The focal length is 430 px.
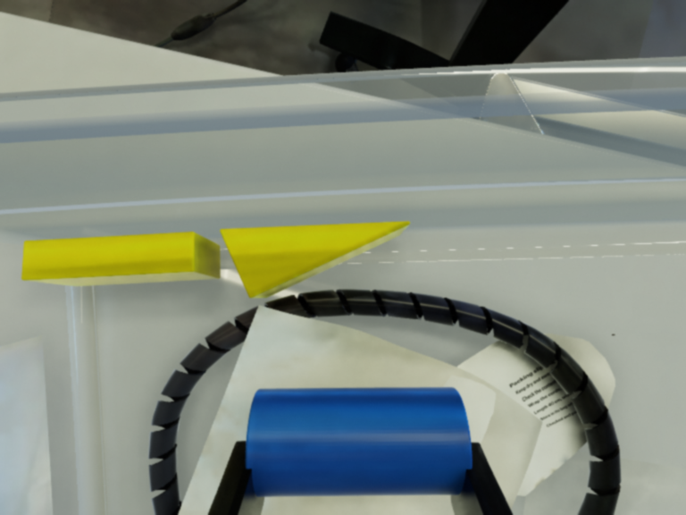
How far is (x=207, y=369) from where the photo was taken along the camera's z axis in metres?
0.174

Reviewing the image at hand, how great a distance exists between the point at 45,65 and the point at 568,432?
261 millimetres

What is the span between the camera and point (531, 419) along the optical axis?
0.174 meters

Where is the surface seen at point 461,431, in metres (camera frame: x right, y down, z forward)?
(0.031, 0.046, 0.115)

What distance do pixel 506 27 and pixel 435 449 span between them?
654 mm

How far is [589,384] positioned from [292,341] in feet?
0.374

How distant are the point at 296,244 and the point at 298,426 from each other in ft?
0.190

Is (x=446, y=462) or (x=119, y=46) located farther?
(x=119, y=46)

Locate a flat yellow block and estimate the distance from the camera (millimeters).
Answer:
(109, 253), 148 millimeters

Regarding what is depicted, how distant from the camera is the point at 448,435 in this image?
115 mm

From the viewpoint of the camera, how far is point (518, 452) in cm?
17.3

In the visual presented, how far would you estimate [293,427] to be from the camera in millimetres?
116

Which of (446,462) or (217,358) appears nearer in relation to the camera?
(446,462)

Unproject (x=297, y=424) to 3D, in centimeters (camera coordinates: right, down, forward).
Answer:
(-1.2, 4.5, 11.6)

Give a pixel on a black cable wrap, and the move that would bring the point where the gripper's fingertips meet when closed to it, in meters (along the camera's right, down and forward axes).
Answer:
(599, 477), offset (0.094, 0.021, 0.032)

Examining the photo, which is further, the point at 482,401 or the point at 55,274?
the point at 482,401

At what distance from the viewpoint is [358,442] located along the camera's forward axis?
114 mm

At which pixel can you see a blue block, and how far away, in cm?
(310, 438), 11.4 cm

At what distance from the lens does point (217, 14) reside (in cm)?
91.4

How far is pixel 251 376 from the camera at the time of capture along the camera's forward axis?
172 mm
